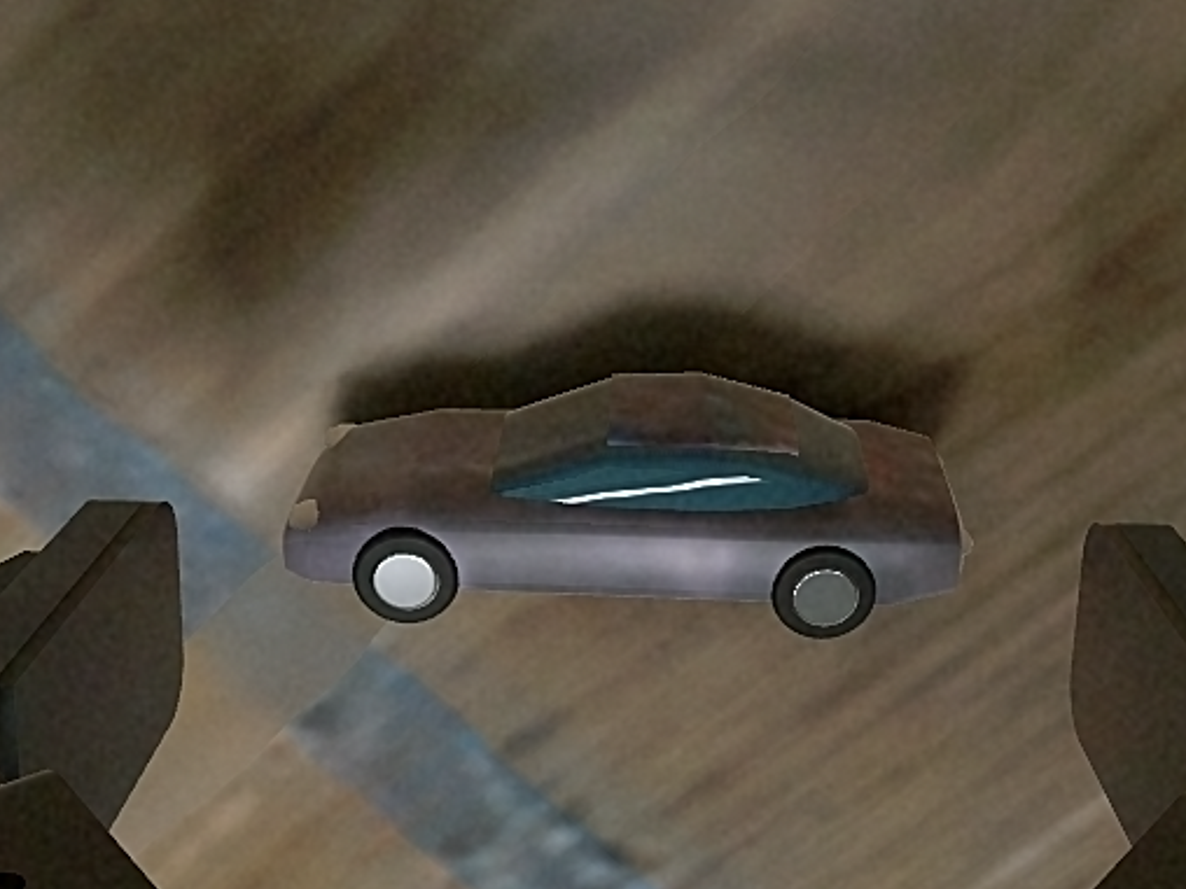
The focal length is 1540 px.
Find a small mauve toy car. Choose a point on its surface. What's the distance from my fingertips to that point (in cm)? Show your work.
Where the fingertips would meet: at (632, 578), depth ≈ 15.2 cm
Small mauve toy car: at (461, 502), depth ≈ 15.8 cm
Forward = object depth − fingertip depth = 15.8 − 15.2 = 0.6 cm
Right of the fingertips ≈ -1.8 cm
Down from the fingertips ≈ -0.7 cm
Distance = √(forward² + right² + down²) = √(0.6² + (-1.8)² + (-0.7)²) = 2.0 cm
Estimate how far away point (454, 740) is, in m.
0.20
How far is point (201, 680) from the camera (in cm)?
19.6
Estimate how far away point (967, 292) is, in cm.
17.9
